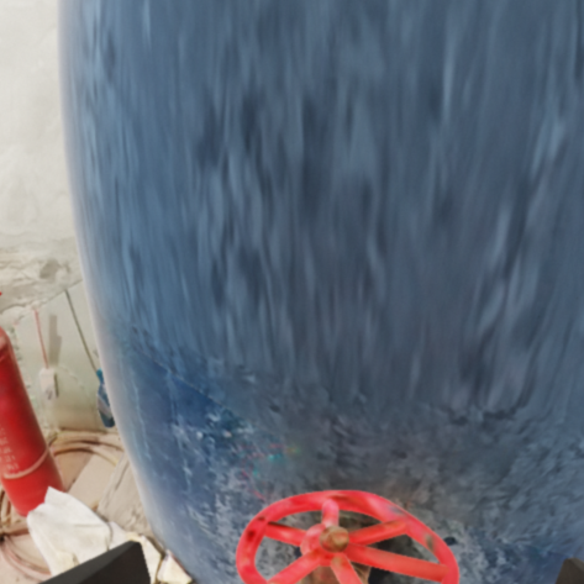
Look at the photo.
How far into the scene is the red cylinder seen at 17,468, counting from the camera? Depth: 86.1 centimetres.
Give the depth of the spot at 513,357 relative to the camera. Depth: 16.8 centimetres.
closer one? the spot at 493,305 / the spot at 436,90 The spot at 436,90 is closer to the camera.
How much more depth does the spot at 327,288 have than the red valve wheel seen at 250,541? by 2.3 centimetres
Depth reading at the spot at 492,132? About 13.9 centimetres.
Can you tell how far the spot at 567,514 is from the camera? It's about 20.7 centimetres away.
Tell me the distance from the viewpoint to the spot at 325,62. About 14.5 centimetres from the camera.
